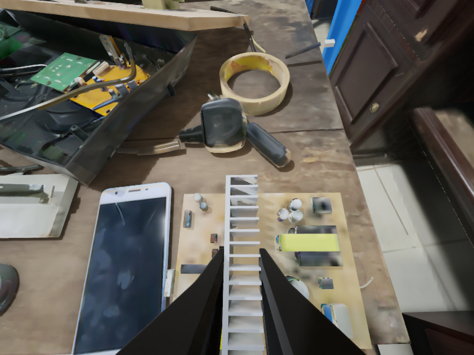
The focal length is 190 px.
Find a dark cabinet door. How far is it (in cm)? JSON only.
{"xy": [374, 70], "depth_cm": 52.1}
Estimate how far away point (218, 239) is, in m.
0.134
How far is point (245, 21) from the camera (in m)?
0.280
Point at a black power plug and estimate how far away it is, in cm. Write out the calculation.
Pixel: (232, 124)
Edge pixels: (207, 149), (223, 98)
Size in the image = sqrt((223 - 207)^2 + (149 - 98)^2) = 53 px
Actual size: about 6.0 cm
Distance = focal length * actual size / size in the image = 190 * 6.0 / 53 = 21.5 cm
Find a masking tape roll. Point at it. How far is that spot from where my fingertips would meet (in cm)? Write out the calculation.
Where the fingertips would meet: pixel (242, 257), depth: about 10.5 cm
Masking tape roll: pixel (249, 63), depth: about 26.0 cm
Forward = object depth - fingertip depth = 26.0 - 10.5 = 15.5 cm
Right of the fingertips: about 1.4 cm
Down from the fingertips: about -19.9 cm
Distance = sqrt(forward^2 + right^2 + down^2) = sqrt(15.5^2 + 1.4^2 + (-19.9)^2) = 25.3 cm
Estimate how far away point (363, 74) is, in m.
0.560
